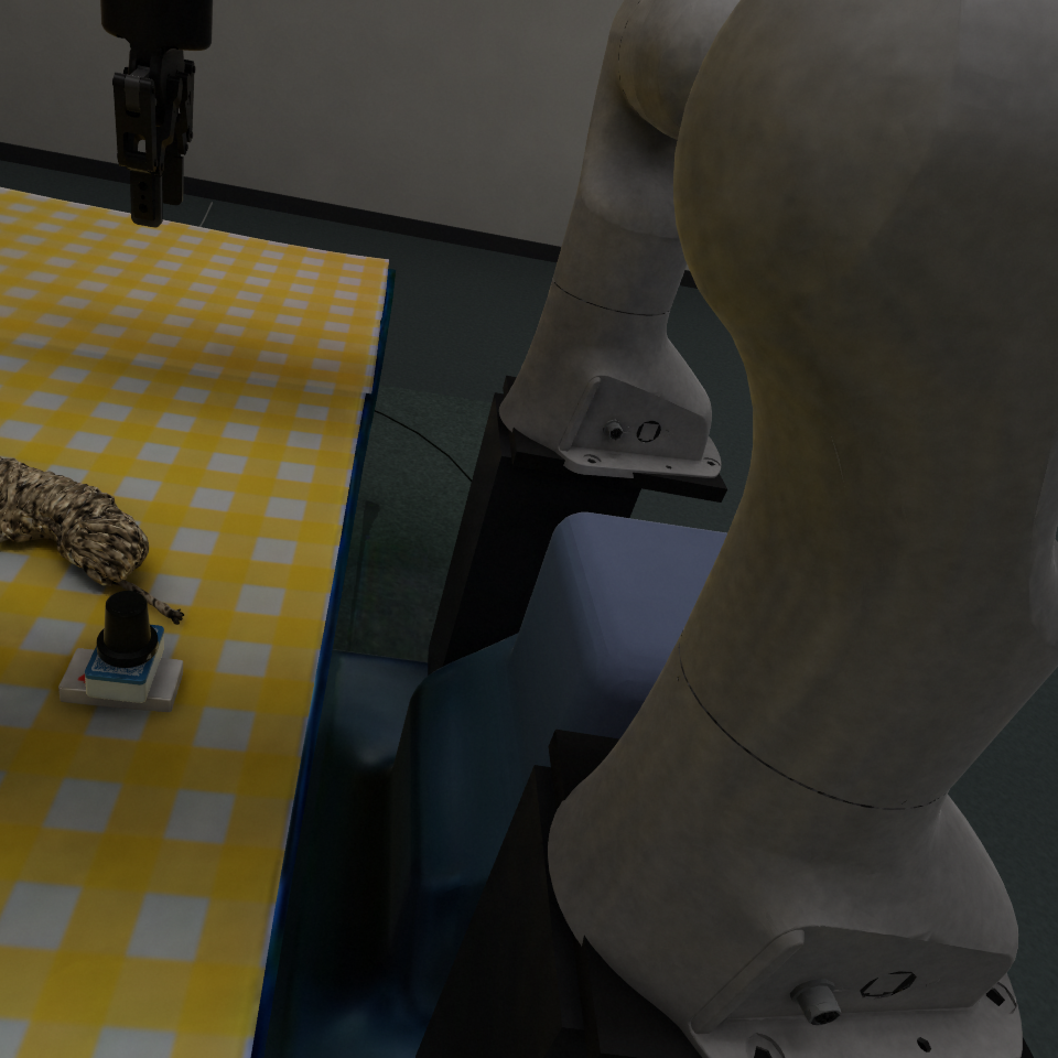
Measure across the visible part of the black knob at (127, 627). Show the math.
True size ≈ 4.0 cm
Opposite edges: (127, 590), (127, 667)
Size in pixels = 667 - 590 = 77 px
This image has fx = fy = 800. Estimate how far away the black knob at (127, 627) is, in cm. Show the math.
Distance = focal length · true size / size in pixels = 800 · 4.0 / 77 = 41.6 cm
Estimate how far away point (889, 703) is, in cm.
25.5
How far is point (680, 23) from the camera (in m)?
0.53
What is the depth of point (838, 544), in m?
0.24
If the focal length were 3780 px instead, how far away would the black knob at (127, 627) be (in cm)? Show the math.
Distance = focal length · true size / size in pixels = 3780 · 4.0 / 77 = 196.4 cm
